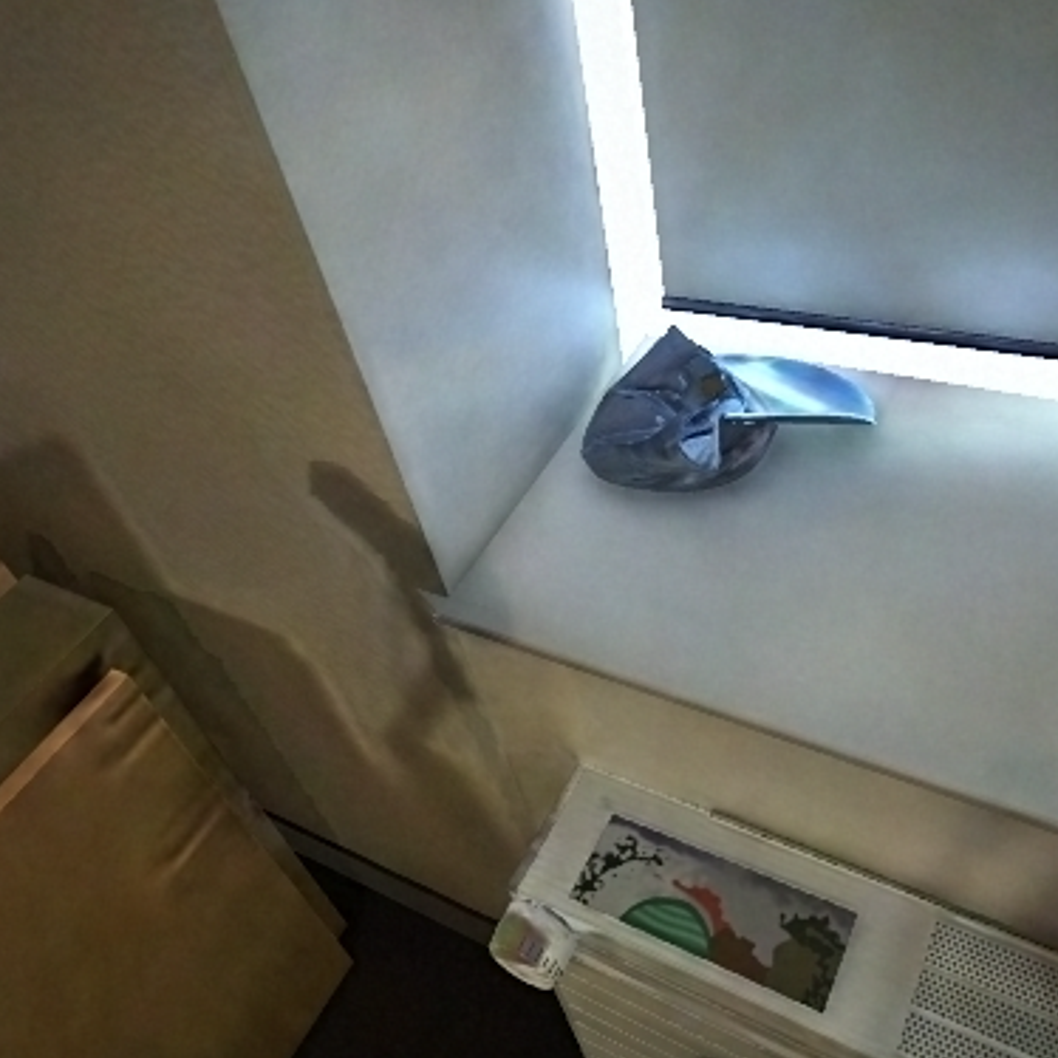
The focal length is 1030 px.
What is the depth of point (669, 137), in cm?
84.5
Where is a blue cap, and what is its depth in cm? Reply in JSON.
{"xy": [734, 422], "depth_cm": 78.7}
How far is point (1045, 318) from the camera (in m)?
0.809
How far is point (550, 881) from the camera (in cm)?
79.6
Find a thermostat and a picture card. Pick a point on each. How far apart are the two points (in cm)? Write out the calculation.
Thermostat: pixel (538, 946), depth ≈ 76.5 cm
Picture card: pixel (691, 909), depth ≈ 76.1 cm
Gap across the image ≈ 11.6 cm
Depth gap = 76.5 − 76.1 = 0.4 cm
Distance = √(gap across the image² + depth gap²) = √(11.6² + 0.4²) = 11.6 cm
